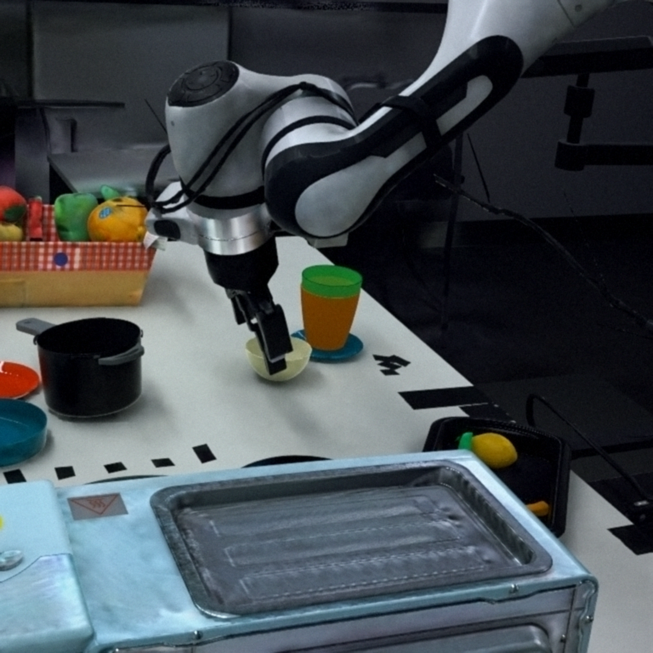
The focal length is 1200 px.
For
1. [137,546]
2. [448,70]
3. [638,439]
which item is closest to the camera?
[137,546]

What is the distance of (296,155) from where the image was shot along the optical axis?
1.05 meters

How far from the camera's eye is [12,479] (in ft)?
3.93

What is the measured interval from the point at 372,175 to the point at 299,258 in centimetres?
86.1

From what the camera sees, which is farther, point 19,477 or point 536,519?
point 19,477

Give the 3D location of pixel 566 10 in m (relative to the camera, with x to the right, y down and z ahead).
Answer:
(0.208, -0.273, 1.040)

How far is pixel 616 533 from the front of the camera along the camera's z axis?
1.20 metres

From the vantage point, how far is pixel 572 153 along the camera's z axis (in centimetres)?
146.9

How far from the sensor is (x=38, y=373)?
1.43 metres

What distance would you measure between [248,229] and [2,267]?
1.768 ft

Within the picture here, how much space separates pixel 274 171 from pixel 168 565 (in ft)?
1.46

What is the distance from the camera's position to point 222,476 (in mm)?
826

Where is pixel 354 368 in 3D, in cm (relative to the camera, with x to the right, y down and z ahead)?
(3.6, 5.3, 152.6)

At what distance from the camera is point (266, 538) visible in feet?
2.52

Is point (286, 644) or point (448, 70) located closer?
point (286, 644)

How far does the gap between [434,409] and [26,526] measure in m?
0.77

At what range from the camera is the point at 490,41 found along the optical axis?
1023 mm
